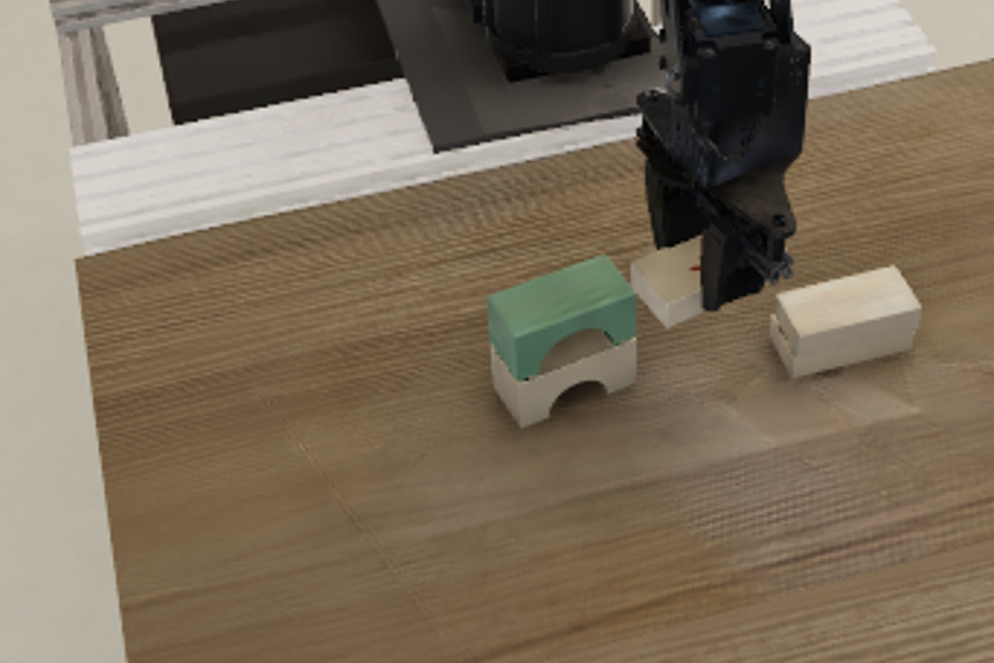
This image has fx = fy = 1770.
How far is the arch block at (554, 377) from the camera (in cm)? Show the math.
Real size ≈ 6.7 cm
Opposite edges: (494, 389), (636, 362)
Apparent size = sqrt((636 - 494)^2 + (389 - 362)^2) = 145 px
Depth = focal length * real size / apparent size = 1770 * 6.7 / 145 = 81.8 cm
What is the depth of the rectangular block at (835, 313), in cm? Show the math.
Real size ≈ 6.3 cm
Opposite edges: (781, 327), (915, 295)
Apparent size = sqrt((915 - 781)^2 + (327 - 295)^2) = 138 px
Depth = focal length * real size / apparent size = 1770 * 6.3 / 138 = 80.8 cm
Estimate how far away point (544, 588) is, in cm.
75.6
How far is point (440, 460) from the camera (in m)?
0.813
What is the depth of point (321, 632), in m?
0.749
